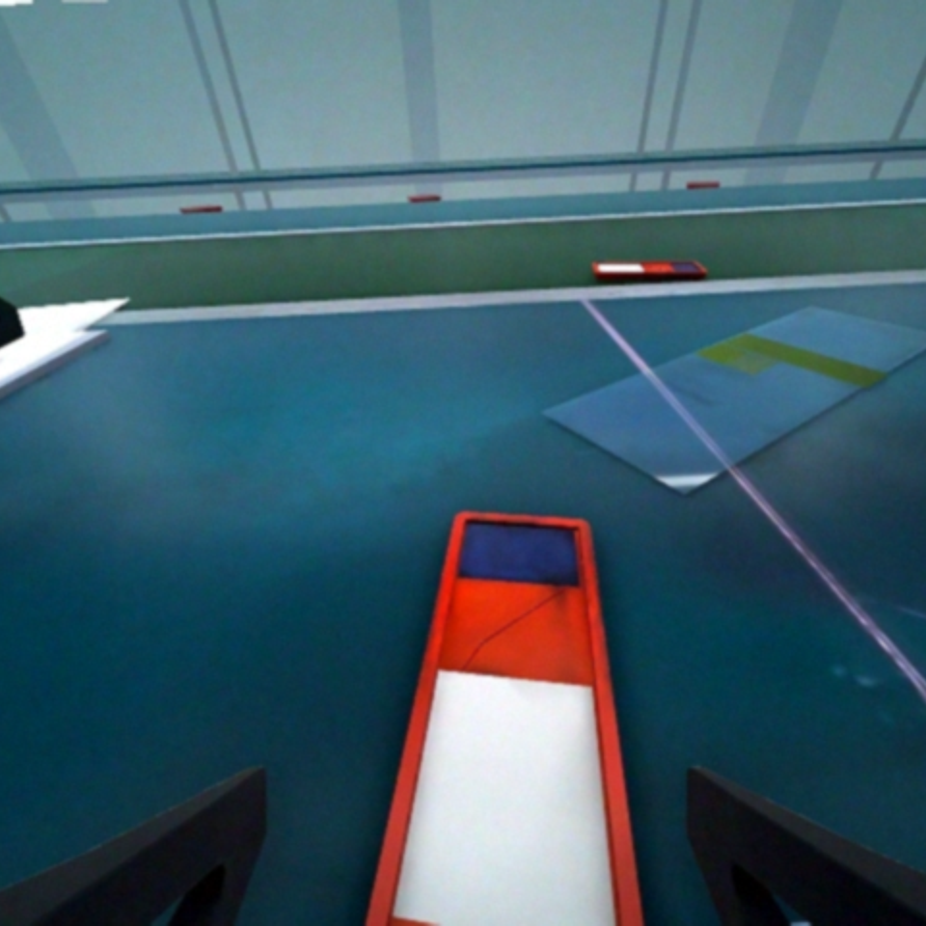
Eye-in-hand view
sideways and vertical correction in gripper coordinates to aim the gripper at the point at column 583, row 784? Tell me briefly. It's 26 mm to the right and 11 mm down.
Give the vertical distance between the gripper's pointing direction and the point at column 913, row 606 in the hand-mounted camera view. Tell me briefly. Jog 16 mm up.
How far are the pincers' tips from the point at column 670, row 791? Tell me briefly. Something like 55 mm.
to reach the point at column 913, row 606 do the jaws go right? Yes
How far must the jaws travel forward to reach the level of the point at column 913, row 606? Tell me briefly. The point at column 913, row 606: 60 mm.
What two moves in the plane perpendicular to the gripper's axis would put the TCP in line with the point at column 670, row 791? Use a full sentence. The gripper should go 48 mm to the right and 15 mm down.
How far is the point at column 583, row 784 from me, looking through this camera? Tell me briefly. Somewhere near 103 mm.
